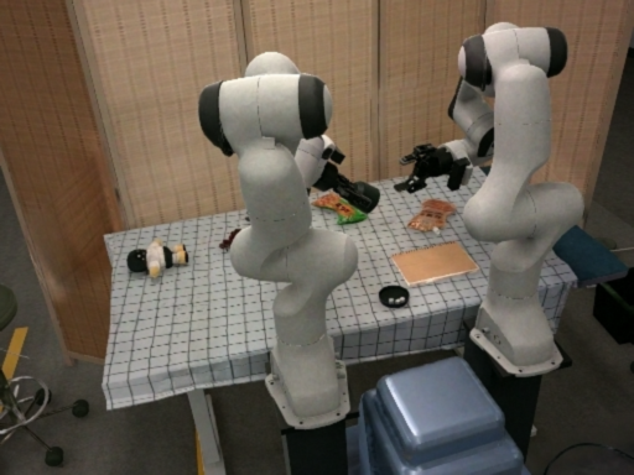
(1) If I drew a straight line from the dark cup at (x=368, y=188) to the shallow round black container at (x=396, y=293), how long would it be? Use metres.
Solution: Straight line: 0.29 meters.
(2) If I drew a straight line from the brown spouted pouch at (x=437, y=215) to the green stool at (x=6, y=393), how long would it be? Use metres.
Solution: Straight line: 1.59 meters.
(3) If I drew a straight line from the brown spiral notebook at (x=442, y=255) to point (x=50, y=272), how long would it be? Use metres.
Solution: Straight line: 1.48 meters.
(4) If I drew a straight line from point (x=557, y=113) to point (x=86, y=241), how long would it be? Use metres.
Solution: Straight line: 1.86 meters.
